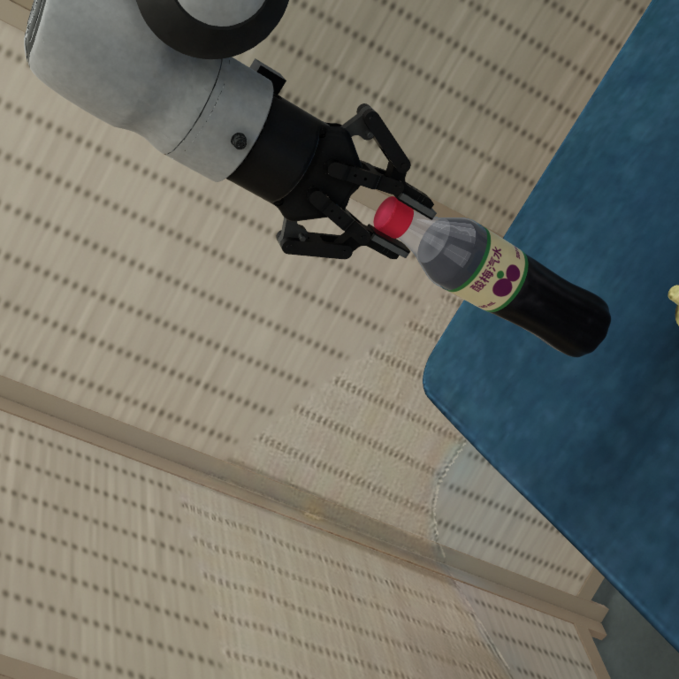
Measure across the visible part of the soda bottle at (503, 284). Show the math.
Real size ≈ 5.9 cm
Endpoints: (488, 311), (522, 251)
Size in the image = √((522 - 488)² + (311 - 251)²) = 69 px
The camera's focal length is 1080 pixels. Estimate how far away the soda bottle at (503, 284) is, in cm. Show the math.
Distance from the camera = focal length × real size / size in the image = 1080 × 5.9 / 69 = 92.3 cm
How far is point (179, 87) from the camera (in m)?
0.768
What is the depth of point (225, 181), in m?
1.494
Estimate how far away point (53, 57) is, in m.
0.743
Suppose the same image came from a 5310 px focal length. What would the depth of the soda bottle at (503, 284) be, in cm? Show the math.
Distance from the camera = focal length × real size / size in the image = 5310 × 5.9 / 69 = 454.0 cm
